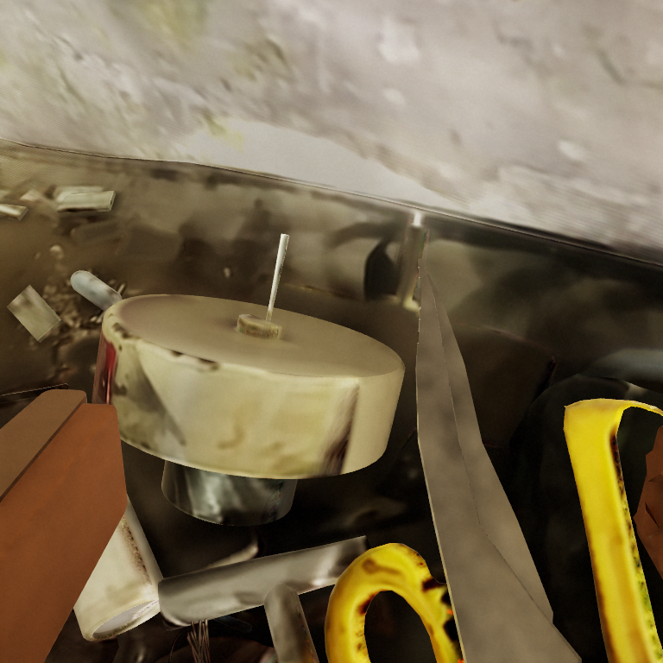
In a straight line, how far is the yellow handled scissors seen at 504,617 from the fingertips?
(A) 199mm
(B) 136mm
(B)
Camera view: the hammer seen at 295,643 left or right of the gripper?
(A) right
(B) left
(B)
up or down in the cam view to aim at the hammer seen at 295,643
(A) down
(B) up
(A)
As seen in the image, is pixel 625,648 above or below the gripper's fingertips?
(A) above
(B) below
(B)
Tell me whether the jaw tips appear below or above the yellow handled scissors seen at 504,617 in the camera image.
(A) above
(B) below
(A)
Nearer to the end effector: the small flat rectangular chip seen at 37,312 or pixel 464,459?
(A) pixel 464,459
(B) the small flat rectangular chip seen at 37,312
(A)
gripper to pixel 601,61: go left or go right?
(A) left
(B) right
(B)
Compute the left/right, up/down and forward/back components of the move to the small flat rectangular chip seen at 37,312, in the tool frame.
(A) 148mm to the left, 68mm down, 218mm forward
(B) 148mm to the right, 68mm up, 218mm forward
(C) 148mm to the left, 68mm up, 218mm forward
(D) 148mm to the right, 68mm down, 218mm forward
(A)
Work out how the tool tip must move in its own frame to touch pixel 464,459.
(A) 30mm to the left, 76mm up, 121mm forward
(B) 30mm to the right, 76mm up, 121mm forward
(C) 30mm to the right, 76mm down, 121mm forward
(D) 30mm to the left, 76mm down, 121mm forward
(C)
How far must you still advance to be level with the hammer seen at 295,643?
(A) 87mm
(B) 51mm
(A)
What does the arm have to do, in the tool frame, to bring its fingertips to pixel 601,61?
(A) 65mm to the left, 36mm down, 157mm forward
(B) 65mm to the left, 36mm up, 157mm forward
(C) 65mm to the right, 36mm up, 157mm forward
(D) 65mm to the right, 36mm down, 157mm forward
(C)
